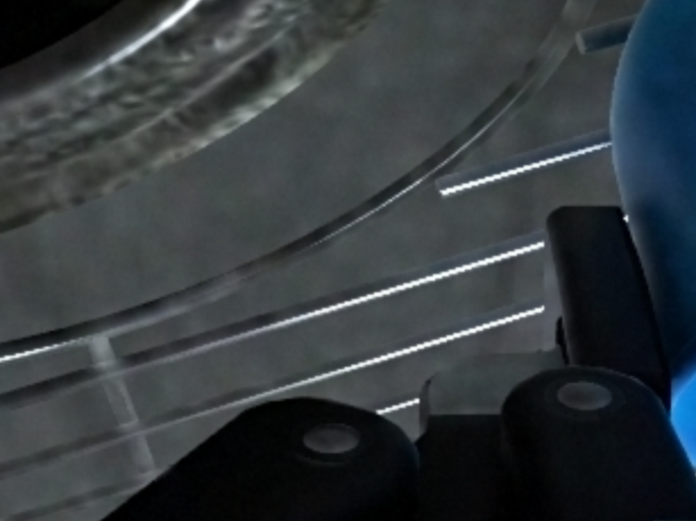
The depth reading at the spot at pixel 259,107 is 22.1 cm.
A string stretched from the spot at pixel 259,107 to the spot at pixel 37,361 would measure 7.6 cm.
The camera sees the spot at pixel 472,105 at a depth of 23.9 cm.
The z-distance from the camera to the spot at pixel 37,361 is 27.5 cm.
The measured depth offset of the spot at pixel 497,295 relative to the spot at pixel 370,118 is 7.9 cm.
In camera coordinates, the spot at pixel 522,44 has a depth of 22.6 cm.
